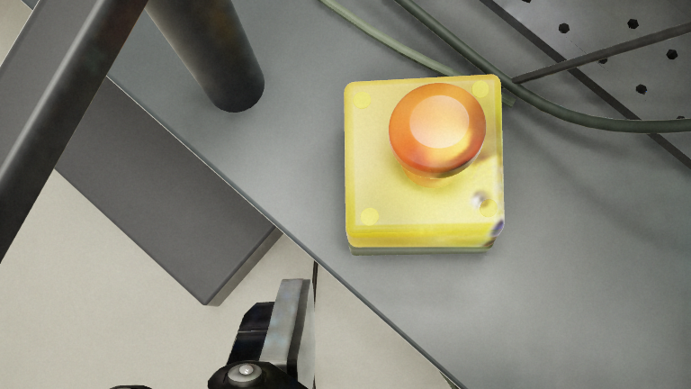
If I'm looking through this camera, how far away is the spot at pixel x=585, y=21?

36.7 cm

How far from the camera would you say the spot at pixel x=683, y=196 is?

35.8 cm

Based on this photo, what's the distance between the stop button near x=403, y=169 and the spot at pixel x=103, y=367?

92.8 cm

how far apart the spot at pixel x=132, y=349 and the spot at pixel x=585, y=21

92.6 cm

Which of the stop button near x=403, y=169 or the spot at pixel x=251, y=283 is the shorter distance from the camera?

The stop button near x=403, y=169

